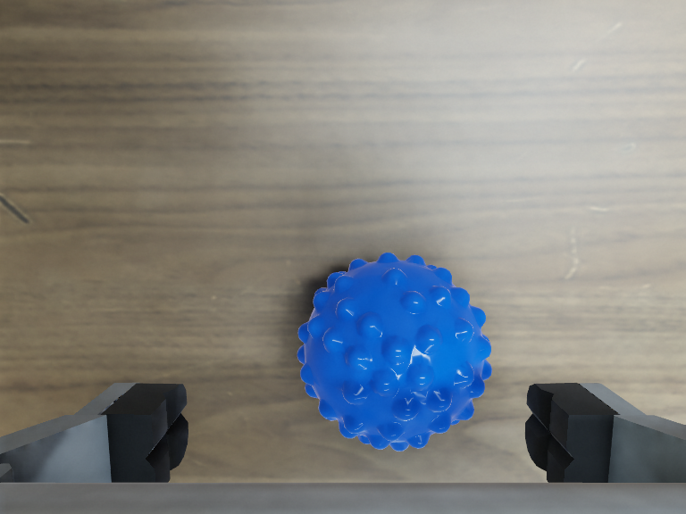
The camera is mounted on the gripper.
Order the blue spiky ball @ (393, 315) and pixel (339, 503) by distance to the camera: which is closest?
Should be pixel (339, 503).
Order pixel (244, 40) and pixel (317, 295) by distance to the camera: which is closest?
Should be pixel (317, 295).
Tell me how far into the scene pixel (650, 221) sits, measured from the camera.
I'd estimate 162 millimetres.
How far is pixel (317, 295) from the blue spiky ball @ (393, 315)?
28 millimetres or so.
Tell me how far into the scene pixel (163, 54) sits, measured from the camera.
It's 156 millimetres away.
